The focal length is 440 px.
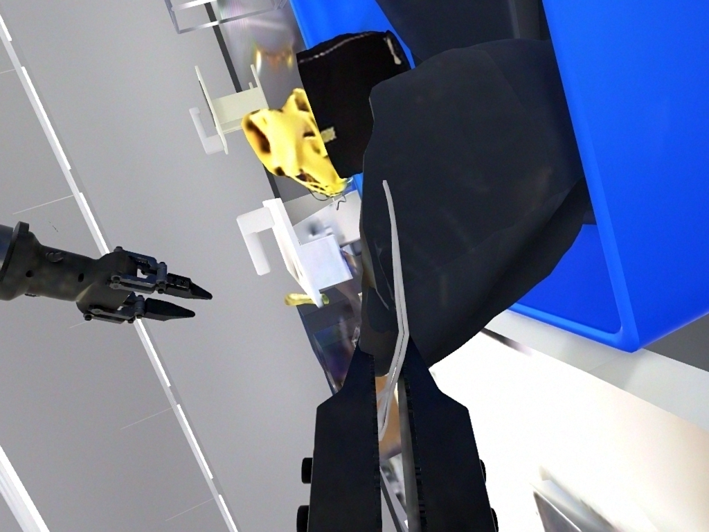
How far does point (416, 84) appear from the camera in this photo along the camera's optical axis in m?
0.17

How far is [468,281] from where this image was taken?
160 mm

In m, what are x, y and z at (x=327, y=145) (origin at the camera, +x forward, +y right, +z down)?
(0.592, -0.036, -0.162)

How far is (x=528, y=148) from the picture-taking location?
210mm

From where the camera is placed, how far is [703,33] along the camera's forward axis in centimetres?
22.9

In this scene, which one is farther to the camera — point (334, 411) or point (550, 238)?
point (550, 238)

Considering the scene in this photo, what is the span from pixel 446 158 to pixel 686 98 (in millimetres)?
169

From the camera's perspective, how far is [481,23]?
0.37 m

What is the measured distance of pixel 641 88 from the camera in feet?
0.73

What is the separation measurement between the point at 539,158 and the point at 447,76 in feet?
0.21

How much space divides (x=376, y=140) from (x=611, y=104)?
0.15m

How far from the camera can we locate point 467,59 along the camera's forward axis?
0.21m

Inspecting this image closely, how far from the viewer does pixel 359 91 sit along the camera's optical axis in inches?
22.21

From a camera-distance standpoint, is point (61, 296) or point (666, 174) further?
point (61, 296)

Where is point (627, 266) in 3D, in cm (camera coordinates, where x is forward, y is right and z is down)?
(22.9, 14.2, 0.0)

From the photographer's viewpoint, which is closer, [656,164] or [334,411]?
[334,411]

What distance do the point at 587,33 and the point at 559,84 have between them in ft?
0.14
